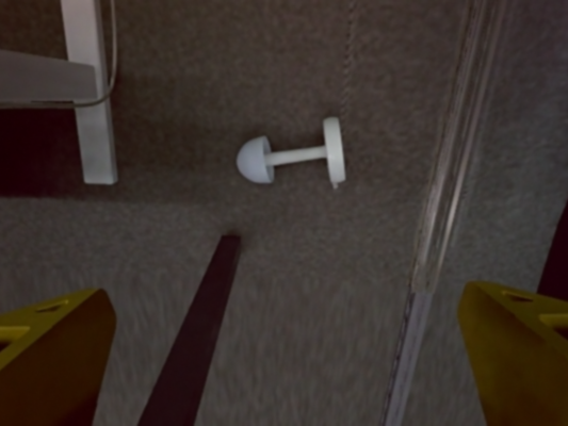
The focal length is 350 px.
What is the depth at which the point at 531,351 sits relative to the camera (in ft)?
0.224

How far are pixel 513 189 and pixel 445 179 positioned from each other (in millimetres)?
171

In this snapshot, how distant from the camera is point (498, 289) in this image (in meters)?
0.086

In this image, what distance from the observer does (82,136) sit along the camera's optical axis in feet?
2.231

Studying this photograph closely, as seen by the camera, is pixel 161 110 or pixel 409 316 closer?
pixel 161 110

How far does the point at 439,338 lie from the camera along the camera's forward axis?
0.857m

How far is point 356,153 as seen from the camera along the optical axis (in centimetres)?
71.7

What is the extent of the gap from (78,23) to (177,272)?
50.7 centimetres

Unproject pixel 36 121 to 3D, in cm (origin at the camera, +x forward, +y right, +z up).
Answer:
(69.8, -47.9, 17.7)

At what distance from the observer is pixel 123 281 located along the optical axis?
0.807 meters

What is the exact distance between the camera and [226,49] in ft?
2.155

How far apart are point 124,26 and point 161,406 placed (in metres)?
0.628

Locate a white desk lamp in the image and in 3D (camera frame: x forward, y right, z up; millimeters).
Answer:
[258, 163], at (636, -45, 89)

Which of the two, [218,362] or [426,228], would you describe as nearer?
[426,228]

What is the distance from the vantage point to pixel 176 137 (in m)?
0.707

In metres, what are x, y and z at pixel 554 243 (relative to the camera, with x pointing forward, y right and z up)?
(0.763, 0.595, -0.067)

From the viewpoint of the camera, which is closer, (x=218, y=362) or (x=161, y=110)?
(x=161, y=110)

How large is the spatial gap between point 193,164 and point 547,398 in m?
0.712
